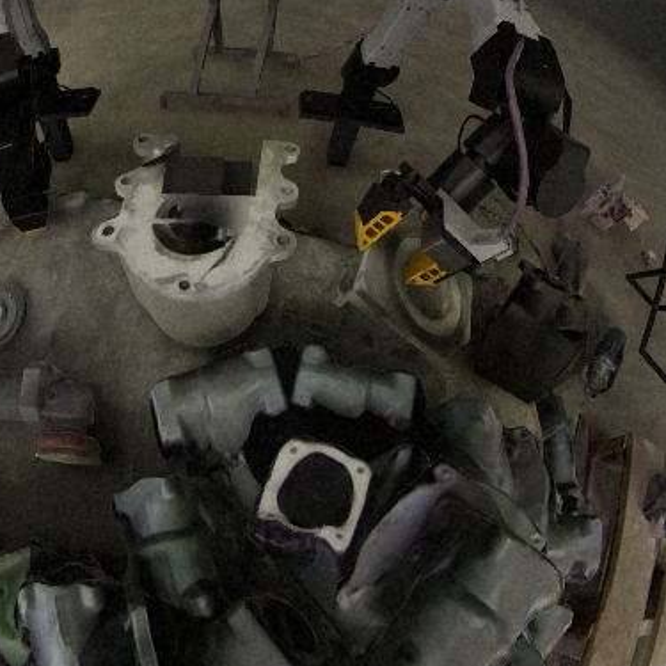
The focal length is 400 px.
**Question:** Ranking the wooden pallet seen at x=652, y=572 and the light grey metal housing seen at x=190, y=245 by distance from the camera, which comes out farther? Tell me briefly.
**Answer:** The wooden pallet is further.

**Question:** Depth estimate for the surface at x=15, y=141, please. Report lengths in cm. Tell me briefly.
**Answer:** Looks like 30.0 cm.

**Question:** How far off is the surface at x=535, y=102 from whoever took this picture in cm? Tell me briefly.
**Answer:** The surface at x=535, y=102 sits about 29.6 cm away.

